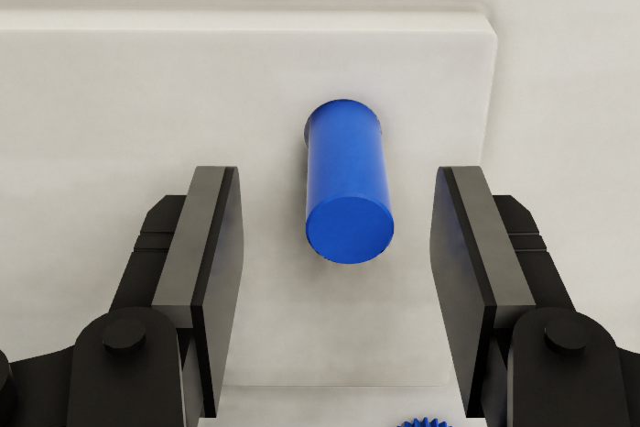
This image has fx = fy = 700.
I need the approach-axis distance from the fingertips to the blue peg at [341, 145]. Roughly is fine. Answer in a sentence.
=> The blue peg at [341, 145] is 2 centimeters ahead.
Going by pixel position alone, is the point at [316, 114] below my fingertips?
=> No.
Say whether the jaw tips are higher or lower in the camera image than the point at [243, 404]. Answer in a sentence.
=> In the camera image, the jaw tips appear higher than the point at [243, 404].
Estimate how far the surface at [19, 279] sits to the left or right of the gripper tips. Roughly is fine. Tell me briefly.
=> Just about 8 centimeters left.
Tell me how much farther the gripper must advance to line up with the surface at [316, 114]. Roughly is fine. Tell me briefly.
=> Estimated 4 centimeters.
